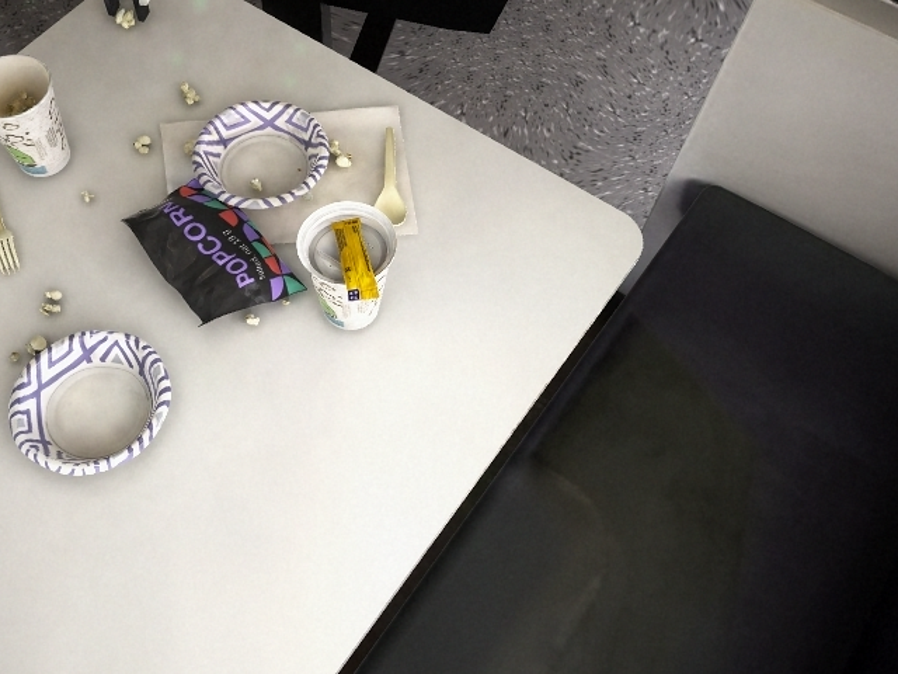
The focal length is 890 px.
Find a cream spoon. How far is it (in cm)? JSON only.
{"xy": [387, 207], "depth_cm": 97.8}
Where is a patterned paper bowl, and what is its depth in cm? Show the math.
Pixel: (80, 400)
Opposite edges: (14, 440), (163, 365)
Size in pixels = √((163 - 14)² + (440 - 365)²) = 167 px
Real size ≈ 15.2 cm
Depth = focal length × real size / size in pixels = 890 × 15.2 / 167 = 81.0 cm
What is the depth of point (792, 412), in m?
1.146
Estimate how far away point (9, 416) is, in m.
0.834
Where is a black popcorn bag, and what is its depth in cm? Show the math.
Pixel: (187, 219)
Opposite edges: (171, 286), (255, 225)
Size in pixels = √((255 - 171)² + (286 - 225)²) = 104 px
Real size ≈ 11.1 cm
Depth = focal length × real size / size in pixels = 890 × 11.1 / 104 = 95.0 cm
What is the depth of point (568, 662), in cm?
100.7
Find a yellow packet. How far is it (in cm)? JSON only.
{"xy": [358, 287], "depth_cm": 78.0}
